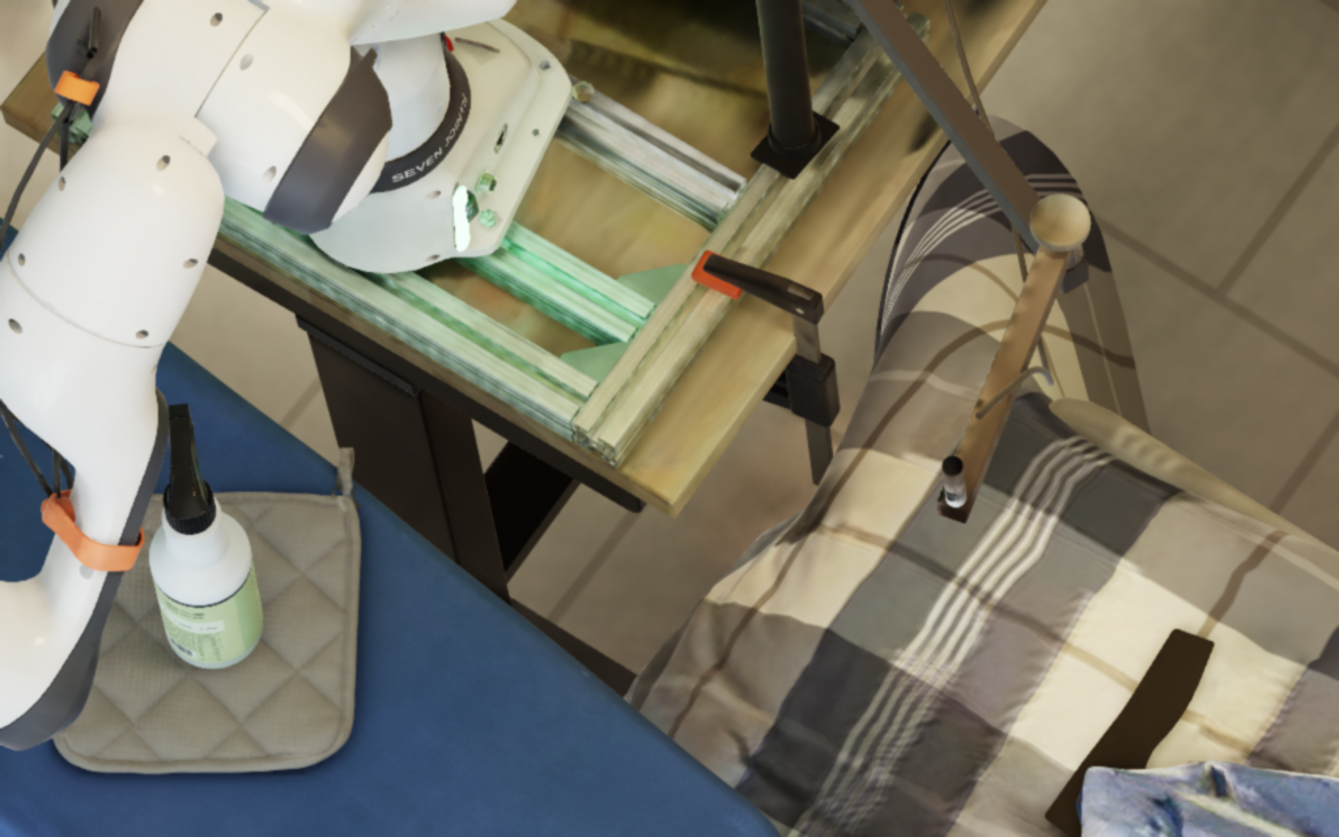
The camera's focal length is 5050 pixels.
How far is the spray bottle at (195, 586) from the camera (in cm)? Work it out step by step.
Real size ≈ 6.7 cm
Edges: (157, 594), (256, 576)
Apparent size = √((256 − 157)² + (594 − 576)²) = 101 px
Distance = focal length × real size / apparent size = 5050 × 6.7 / 101 = 335.0 cm
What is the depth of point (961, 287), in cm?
389.4
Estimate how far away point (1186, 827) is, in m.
3.52
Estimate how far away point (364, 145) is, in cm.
303.1
